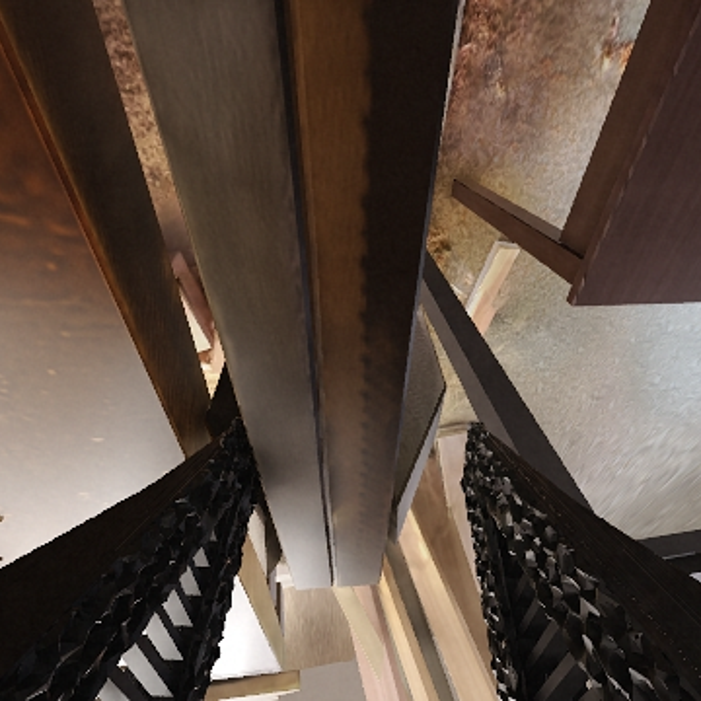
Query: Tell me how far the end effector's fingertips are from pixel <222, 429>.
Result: 0.056 m
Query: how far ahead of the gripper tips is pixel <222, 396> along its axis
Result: 0.036 m
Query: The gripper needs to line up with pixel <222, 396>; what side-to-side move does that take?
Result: left 0.055 m
